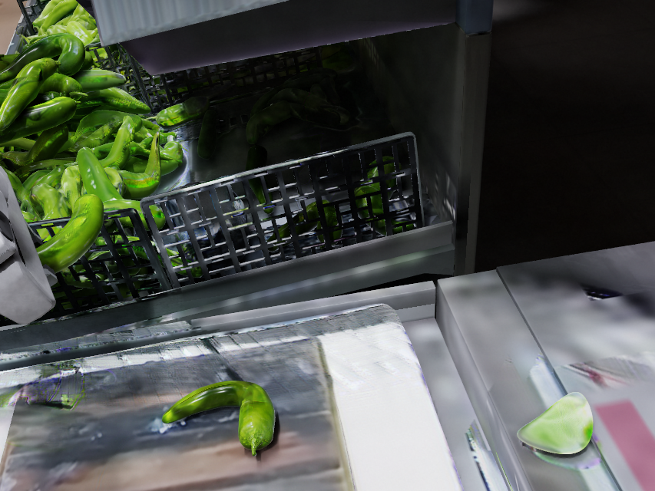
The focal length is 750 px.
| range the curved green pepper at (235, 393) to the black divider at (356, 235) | 28.1cm |
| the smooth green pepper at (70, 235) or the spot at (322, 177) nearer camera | The smooth green pepper at (70, 235) |
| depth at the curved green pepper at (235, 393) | 88.6cm |
